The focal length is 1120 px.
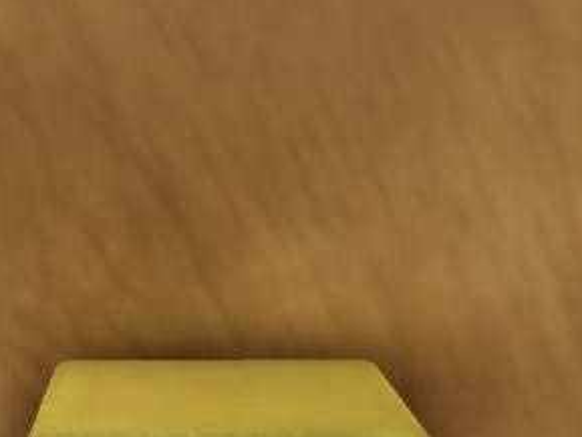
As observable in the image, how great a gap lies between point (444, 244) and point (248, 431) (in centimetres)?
4.0

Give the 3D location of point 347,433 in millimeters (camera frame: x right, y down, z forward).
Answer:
(5, 20, 103)

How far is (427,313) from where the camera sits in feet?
0.434

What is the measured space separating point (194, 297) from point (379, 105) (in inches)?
1.19

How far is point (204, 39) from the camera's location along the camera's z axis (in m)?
0.125

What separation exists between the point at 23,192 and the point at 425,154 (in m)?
0.046

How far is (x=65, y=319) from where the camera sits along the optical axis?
12.8 cm

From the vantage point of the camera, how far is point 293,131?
0.127m

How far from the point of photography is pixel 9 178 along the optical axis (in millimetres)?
124

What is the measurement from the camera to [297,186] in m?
0.128

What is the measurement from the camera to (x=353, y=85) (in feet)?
0.418

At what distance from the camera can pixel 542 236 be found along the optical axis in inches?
5.21

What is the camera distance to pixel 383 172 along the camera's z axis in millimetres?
129

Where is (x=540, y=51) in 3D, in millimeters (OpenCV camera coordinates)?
(28, -19, 129)

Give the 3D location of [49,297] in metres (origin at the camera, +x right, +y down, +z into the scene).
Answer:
(-0.028, 0.009, 0.127)

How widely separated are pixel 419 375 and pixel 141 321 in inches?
1.31

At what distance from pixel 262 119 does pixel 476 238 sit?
0.028 meters
